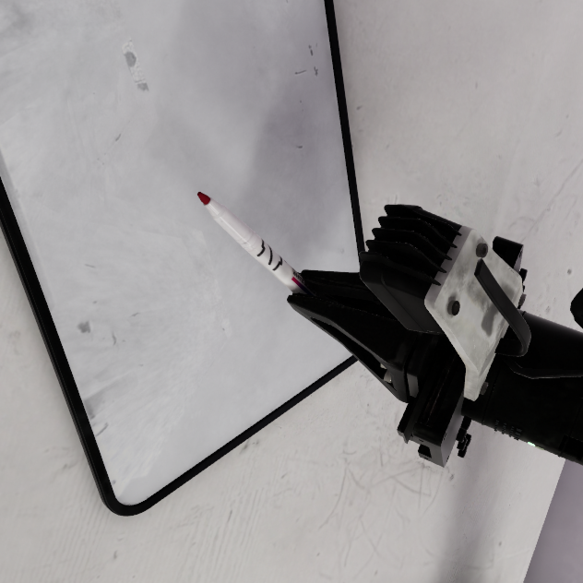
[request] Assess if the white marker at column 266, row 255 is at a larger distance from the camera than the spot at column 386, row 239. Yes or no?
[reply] Yes
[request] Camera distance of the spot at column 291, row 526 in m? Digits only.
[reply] 0.53
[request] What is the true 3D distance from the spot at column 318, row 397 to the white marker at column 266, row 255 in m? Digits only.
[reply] 0.17
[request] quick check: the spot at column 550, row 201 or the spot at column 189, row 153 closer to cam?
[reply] spot at column 189, row 153
